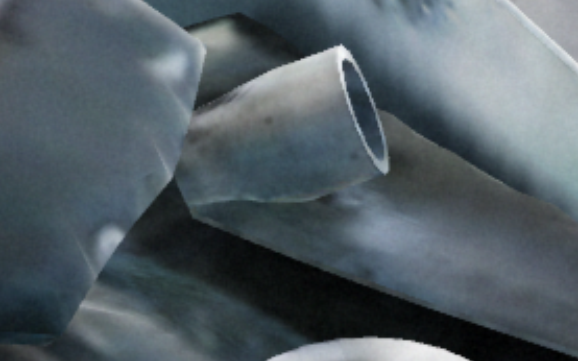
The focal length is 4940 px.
How far from the spot at (336, 28) is the scrap plate located at (466, 234)? A rough figure will do.
=> ~5 cm
How far is the scrap plate located at (466, 234) from where the picture was taken? A rough figure will do.
=> ~55 cm
Work out how far the spot at (190, 105) is from the camera's viewpoint. A rough figure will do.
=> ~52 cm
What is the distance between the camera and the spot at (84, 7)? A rough figure will do.
=> ~52 cm
Depth estimate for the spot at (336, 28), please. A rough figure will do.
=> ~59 cm
Checking: how far is the spot at (426, 105) from my camera right now? A rough figure will do.
=> ~58 cm
Give me the depth of the spot at (336, 249). A rough figure will do.
=> ~54 cm
Find the depth of the spot at (184, 63). A rough figure will do.
=> ~52 cm
